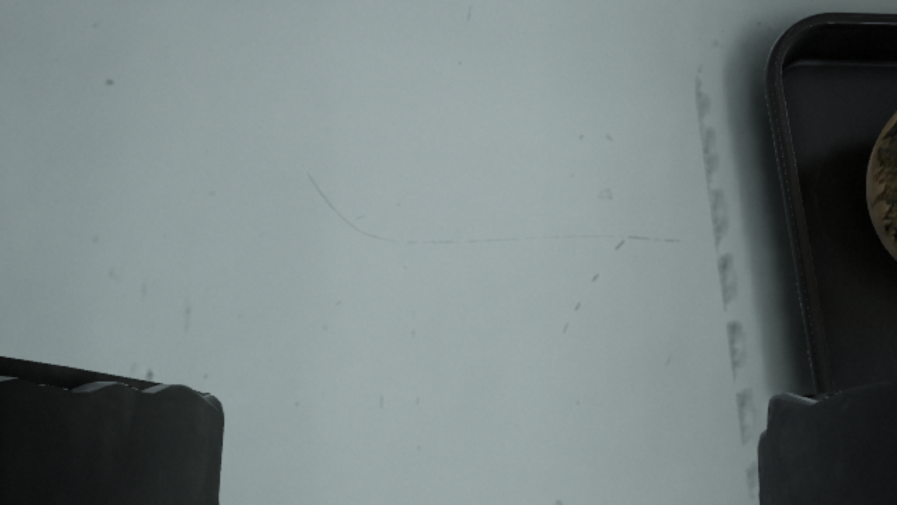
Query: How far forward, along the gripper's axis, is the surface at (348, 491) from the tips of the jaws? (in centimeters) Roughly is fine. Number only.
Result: 17
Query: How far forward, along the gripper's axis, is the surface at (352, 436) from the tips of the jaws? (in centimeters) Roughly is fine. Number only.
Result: 19
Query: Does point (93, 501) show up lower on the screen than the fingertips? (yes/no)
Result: yes
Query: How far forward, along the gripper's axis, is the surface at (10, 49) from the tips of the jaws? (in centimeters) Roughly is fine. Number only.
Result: 28
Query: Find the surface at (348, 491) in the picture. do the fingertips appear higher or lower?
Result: higher
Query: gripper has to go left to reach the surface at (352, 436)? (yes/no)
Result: yes
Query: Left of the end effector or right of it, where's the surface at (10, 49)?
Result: left
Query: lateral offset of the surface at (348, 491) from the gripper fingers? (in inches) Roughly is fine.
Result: left by 2
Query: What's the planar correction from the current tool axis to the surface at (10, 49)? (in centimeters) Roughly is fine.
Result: left by 19 and down by 5
